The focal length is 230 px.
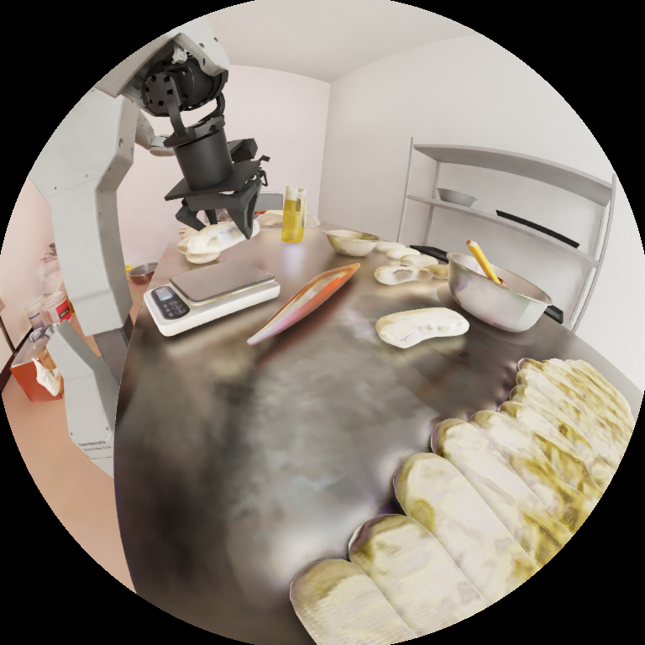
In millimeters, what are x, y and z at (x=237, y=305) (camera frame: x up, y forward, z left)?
(21, 264, 104)

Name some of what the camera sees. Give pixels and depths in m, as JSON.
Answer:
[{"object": "cream dough log", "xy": [218, 243], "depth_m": 0.218}, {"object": "large mixing bowl", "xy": [499, 303], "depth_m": 0.270}, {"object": "dough strip", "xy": [448, 507], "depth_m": 0.081}, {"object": "brown tapered rolling pin", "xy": [302, 306], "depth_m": 0.253}]

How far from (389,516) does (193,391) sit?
0.546ft

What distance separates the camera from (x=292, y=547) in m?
0.076

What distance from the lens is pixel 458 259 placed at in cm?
41.7

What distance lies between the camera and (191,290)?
9.78 inches

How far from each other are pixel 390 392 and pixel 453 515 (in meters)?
0.116

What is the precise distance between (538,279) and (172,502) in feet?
6.634

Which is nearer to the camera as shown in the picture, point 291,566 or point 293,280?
point 291,566

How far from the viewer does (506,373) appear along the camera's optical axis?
0.208m

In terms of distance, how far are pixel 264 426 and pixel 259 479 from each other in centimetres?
4.1

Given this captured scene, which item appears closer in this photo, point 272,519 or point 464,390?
point 272,519

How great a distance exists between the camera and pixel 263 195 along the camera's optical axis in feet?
5.181

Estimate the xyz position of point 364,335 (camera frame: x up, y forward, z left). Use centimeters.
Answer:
(-1.5, 25.6, -4.7)

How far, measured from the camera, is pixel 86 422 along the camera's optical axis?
0.402 m

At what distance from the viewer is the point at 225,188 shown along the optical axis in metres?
0.184

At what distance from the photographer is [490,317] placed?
0.962 feet

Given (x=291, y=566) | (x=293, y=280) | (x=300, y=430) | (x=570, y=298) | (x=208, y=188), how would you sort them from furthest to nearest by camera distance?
(x=570, y=298) → (x=293, y=280) → (x=208, y=188) → (x=300, y=430) → (x=291, y=566)
